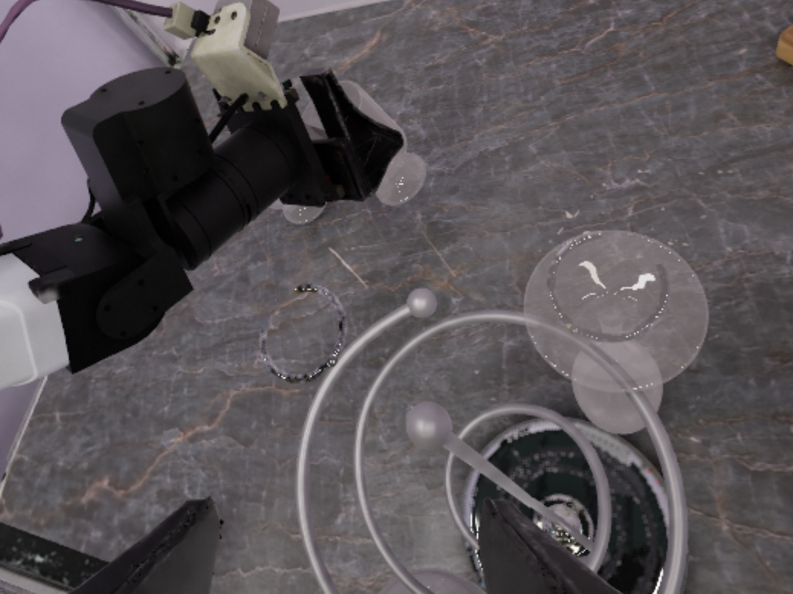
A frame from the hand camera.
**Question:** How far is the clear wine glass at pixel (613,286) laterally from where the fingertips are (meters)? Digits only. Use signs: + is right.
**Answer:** 0.108

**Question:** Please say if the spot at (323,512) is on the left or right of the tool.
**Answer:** left

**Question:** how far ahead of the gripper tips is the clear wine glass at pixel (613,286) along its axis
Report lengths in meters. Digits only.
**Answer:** 0.120

